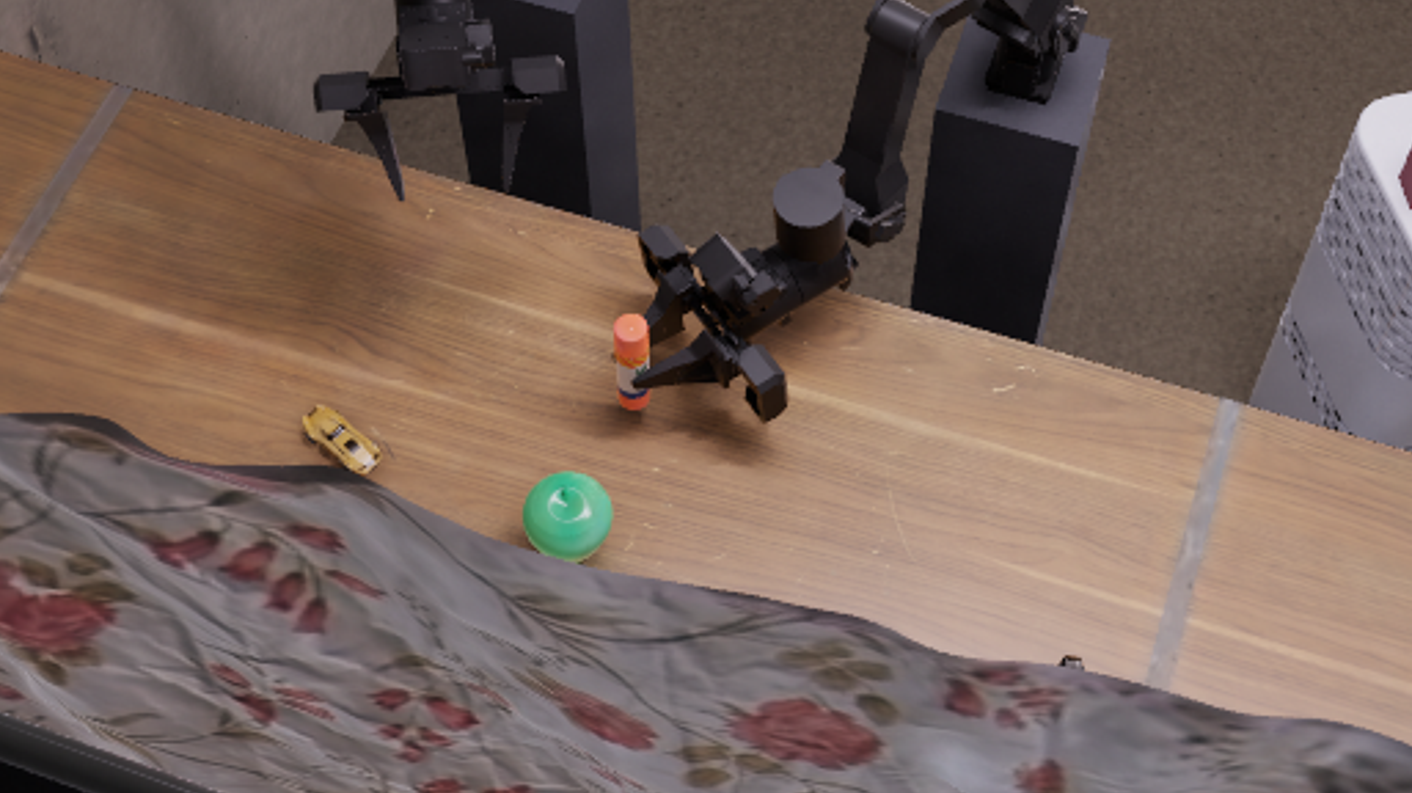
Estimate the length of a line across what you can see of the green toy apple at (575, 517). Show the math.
Actual span ≈ 6.8 cm
Endpoints: (526, 503), (610, 527)
Span in the image = sqrt((610 - 526)^2 + (527 - 503)^2) = 87 px
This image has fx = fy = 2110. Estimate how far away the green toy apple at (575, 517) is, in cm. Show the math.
Depth = focal length * actual span / span in the image = 2110 * 6.8 / 87 = 164.9 cm
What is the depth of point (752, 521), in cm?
173.6
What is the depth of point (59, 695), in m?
1.004
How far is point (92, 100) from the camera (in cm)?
193.0
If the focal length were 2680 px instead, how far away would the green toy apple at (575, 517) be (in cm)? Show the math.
Depth = focal length * actual span / span in the image = 2680 * 6.8 / 87 = 209.5 cm
